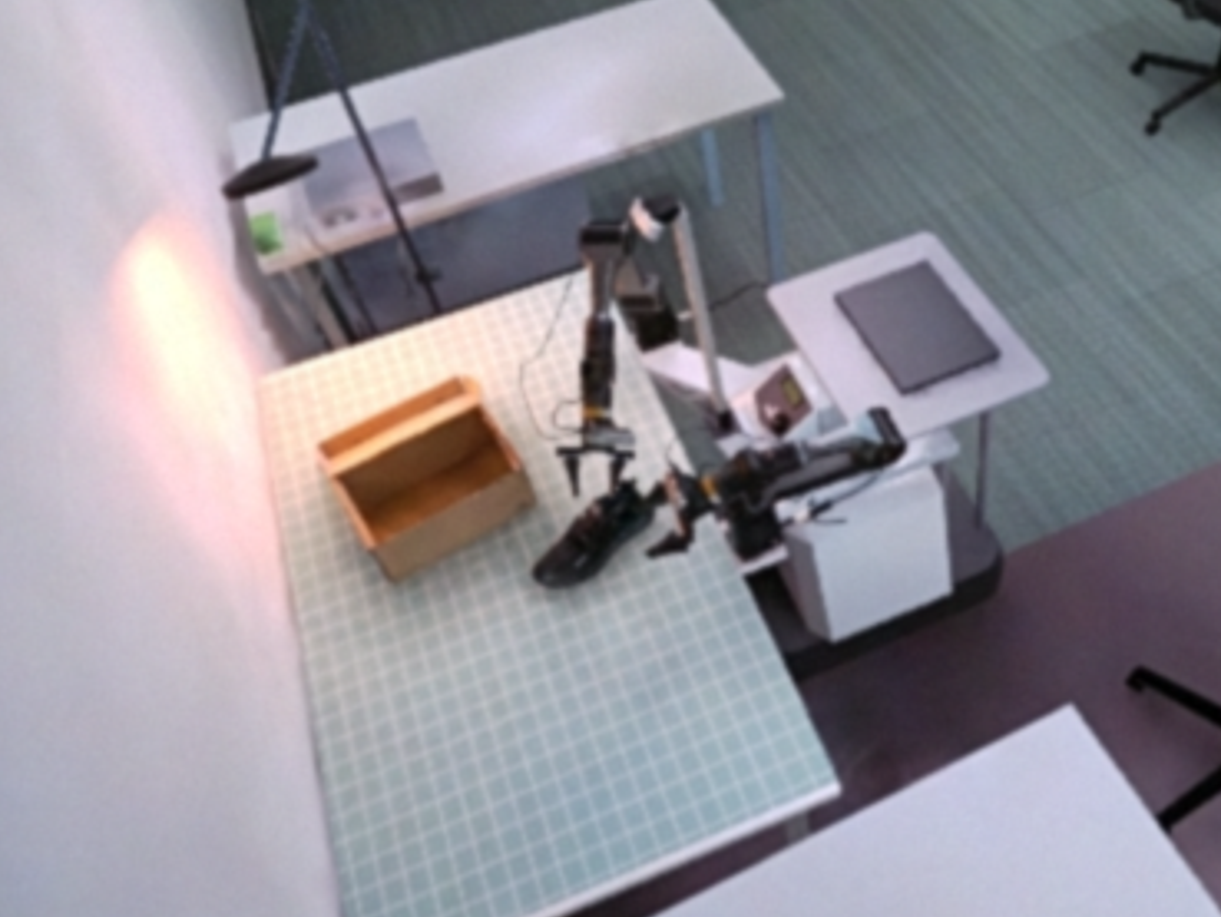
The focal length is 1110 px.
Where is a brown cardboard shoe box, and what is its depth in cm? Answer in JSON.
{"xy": [445, 445], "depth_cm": 225.3}
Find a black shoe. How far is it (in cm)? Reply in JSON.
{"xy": [567, 564], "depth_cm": 207.7}
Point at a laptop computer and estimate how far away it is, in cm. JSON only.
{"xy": [908, 345], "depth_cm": 230.0}
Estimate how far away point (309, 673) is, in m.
2.028
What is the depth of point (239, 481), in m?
2.111
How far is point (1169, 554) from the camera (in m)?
2.912
